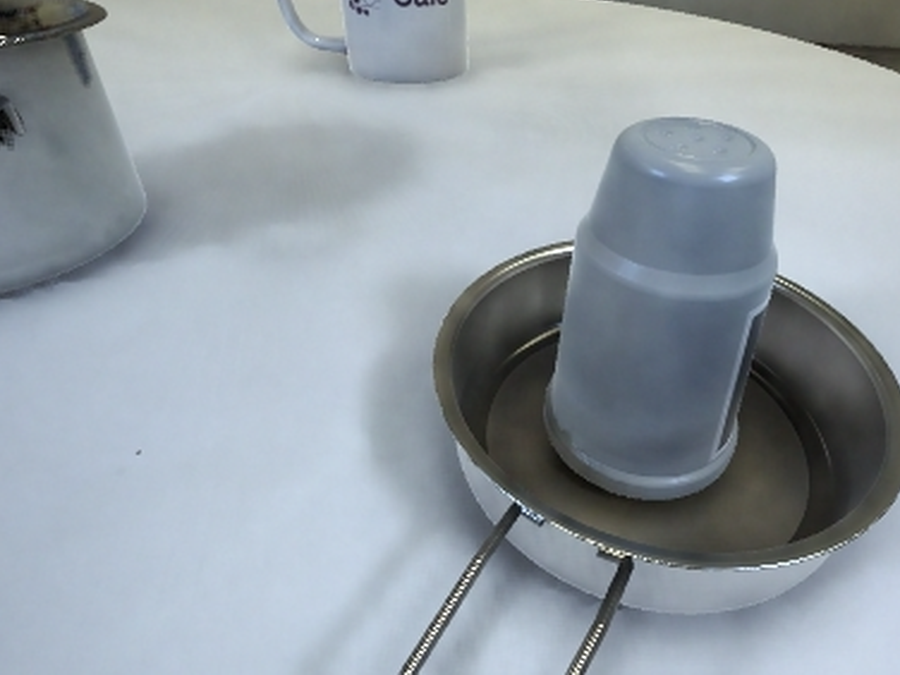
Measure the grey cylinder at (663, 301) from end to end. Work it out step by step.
Real span: about 7.6 cm
Edges: (618, 495), (707, 120)
Span in pixels = sqrt((707 - 618)^2 + (495 - 120)^2) = 385 px
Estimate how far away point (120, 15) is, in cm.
50.0
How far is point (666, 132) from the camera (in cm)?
10.1
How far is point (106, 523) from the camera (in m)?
0.116
